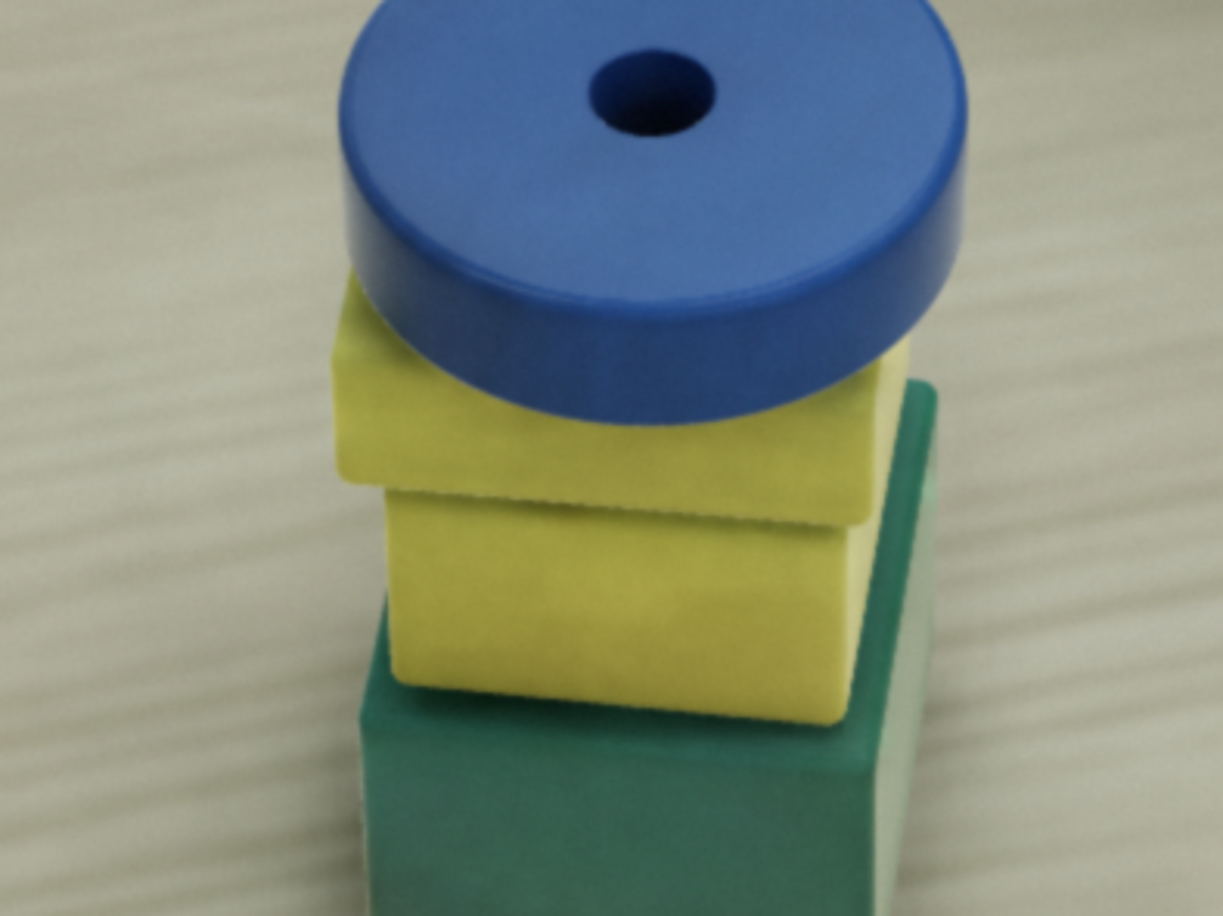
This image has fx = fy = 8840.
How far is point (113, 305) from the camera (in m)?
0.601
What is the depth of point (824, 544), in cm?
52.4
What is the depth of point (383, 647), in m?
0.543
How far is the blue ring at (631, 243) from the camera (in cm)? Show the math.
True span ≈ 3.7 cm
Edge pixels: (338, 158), (968, 158)
Span in pixels = 968 − 338 = 630 px
Depth = focal length × true span / span in pixels = 8840 × 3.7 / 630 = 51.9 cm
